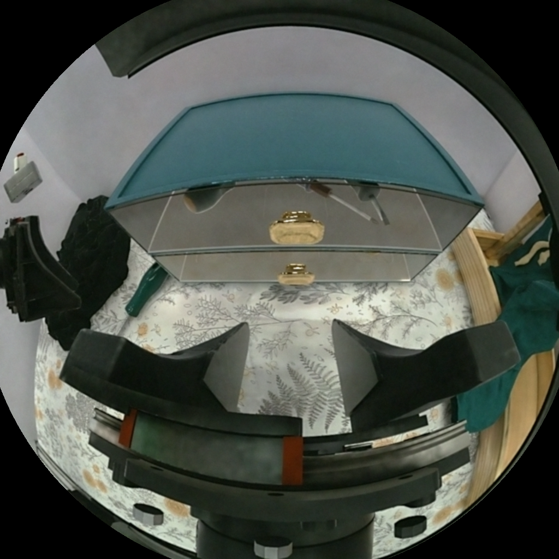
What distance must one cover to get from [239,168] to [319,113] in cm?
13.2

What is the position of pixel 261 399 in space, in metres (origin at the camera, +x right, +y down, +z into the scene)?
(-0.021, 0.137, 0.208)

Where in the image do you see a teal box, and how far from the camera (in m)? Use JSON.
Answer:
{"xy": [418, 173], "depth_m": 0.122}

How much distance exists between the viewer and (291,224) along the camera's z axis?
136 mm

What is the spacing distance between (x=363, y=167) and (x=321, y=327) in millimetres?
179

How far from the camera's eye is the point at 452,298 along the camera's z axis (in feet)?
0.78

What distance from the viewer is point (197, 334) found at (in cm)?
24.4

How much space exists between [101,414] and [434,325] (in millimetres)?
325

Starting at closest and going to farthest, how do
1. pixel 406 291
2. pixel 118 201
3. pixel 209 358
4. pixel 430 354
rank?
1. pixel 430 354
2. pixel 209 358
3. pixel 118 201
4. pixel 406 291

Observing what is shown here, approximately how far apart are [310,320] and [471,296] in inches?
10.40

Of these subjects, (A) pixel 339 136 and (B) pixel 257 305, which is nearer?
(A) pixel 339 136

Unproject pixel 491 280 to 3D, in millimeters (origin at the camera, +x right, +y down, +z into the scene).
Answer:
(307, 1, 187)

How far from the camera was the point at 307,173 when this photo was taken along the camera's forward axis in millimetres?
116

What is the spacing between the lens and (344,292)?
0.26 m

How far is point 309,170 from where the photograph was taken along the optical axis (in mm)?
117

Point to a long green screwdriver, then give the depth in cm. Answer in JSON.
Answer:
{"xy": [146, 288], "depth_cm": 24.8}

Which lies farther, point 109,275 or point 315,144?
point 109,275

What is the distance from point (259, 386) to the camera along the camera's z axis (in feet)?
0.70

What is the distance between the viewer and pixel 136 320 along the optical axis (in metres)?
0.26
